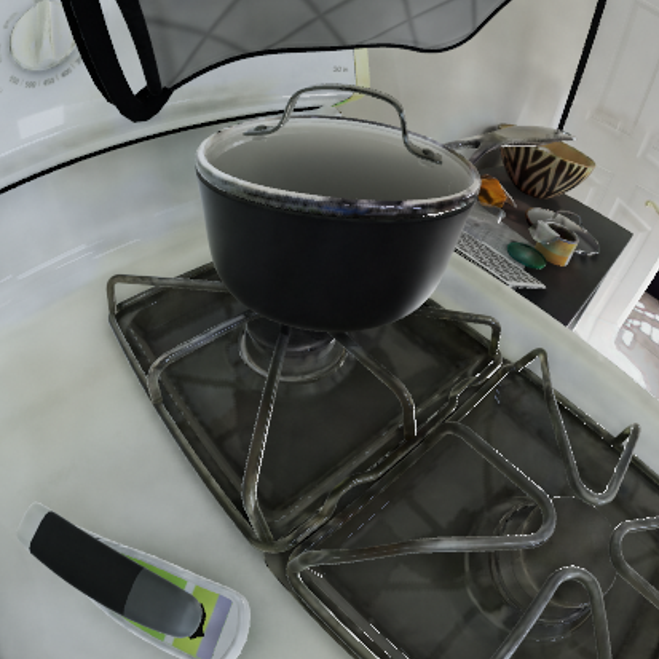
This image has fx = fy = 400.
Q1. The point at 316,453: how much farther than the black saucepan at 303,259? Give it in metres. Roughly is fine.
A1. roughly 0.05 m

Q2. Calculate the distance from the point at 452,2 to the black saucepan at 303,259. Give it in metres. Roughly is fine.
A2. roughly 0.14 m

Q3. please estimate depth for the point at 192,564
Give it in metres. Roughly is fine.
A3. roughly 0.16 m

